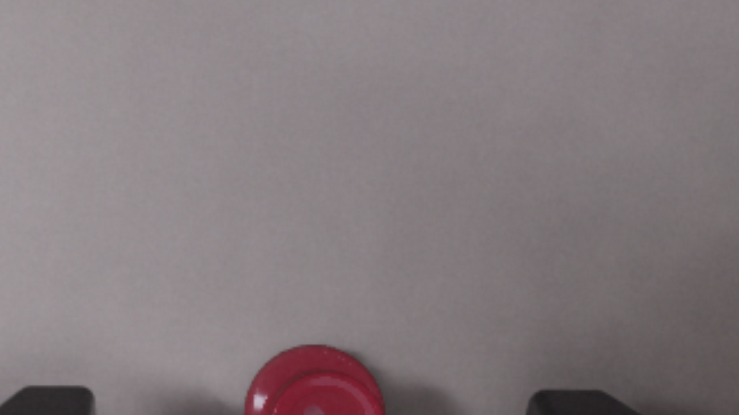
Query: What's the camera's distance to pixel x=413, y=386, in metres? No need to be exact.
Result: 0.13m
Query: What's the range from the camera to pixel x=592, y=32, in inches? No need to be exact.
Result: 5in
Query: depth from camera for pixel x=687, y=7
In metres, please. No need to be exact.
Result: 0.13m
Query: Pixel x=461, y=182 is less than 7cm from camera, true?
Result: no
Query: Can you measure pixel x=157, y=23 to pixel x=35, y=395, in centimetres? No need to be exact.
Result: 3cm
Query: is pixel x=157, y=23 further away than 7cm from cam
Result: yes
